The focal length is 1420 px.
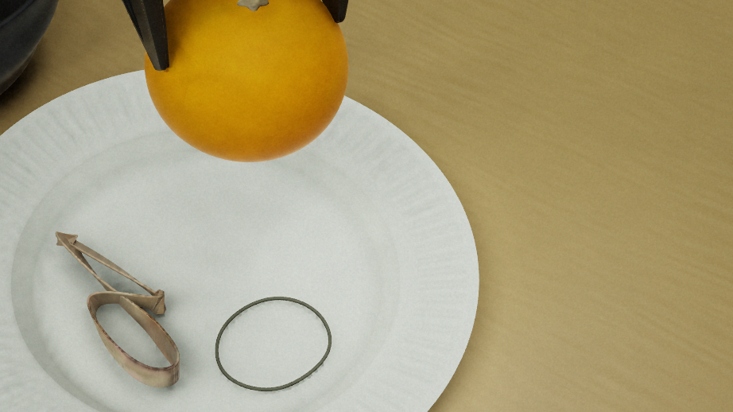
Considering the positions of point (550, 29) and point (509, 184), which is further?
point (550, 29)

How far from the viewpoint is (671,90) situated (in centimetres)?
69.9

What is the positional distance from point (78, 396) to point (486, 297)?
0.585 ft

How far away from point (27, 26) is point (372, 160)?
16.3 cm

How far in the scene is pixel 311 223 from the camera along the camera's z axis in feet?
2.066

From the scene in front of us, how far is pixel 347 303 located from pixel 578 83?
0.177 metres

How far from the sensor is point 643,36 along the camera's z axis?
722mm

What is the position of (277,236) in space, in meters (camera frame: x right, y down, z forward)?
(-0.039, 0.013, 0.624)

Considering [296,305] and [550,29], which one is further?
[550,29]

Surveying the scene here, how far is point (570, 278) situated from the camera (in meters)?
0.623

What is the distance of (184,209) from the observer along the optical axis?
629 millimetres

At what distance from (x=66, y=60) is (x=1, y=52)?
72 millimetres

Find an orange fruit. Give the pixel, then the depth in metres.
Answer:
[239,33], 0.498 metres

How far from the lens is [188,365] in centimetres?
57.9

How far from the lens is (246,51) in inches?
19.51

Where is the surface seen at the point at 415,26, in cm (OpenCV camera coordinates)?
(2.5, -9.0, 71.4)

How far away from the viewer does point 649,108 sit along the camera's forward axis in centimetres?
69.1

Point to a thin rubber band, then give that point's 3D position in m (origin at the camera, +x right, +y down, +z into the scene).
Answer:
(288, 298), at (-0.033, 0.039, 0.601)

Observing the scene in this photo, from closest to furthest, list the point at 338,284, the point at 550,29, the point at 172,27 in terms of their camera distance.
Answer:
the point at 172,27, the point at 338,284, the point at 550,29
